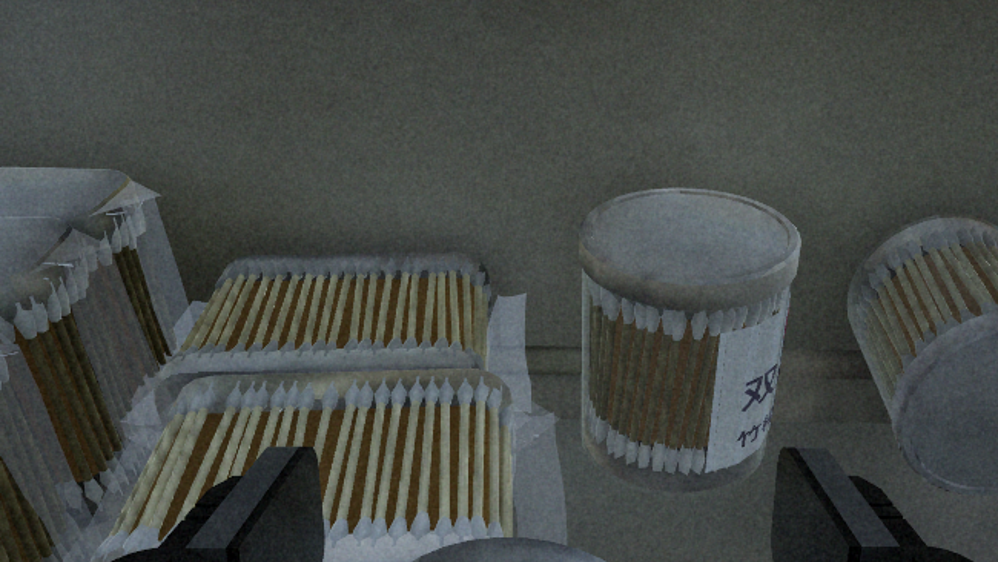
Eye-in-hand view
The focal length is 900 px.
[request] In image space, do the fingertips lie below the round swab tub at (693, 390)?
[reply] Yes
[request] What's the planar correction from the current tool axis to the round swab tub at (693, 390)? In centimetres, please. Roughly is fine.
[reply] Right: 4 centimetres and down: 1 centimetre
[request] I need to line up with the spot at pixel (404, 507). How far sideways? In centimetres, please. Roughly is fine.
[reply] Left: 3 centimetres
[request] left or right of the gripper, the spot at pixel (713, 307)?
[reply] Right
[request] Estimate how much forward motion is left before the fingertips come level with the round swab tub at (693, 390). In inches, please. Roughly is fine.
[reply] 3 inches
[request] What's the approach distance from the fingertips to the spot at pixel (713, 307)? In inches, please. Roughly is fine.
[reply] 3 inches
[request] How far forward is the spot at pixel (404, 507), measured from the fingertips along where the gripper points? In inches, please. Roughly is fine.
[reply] 2 inches
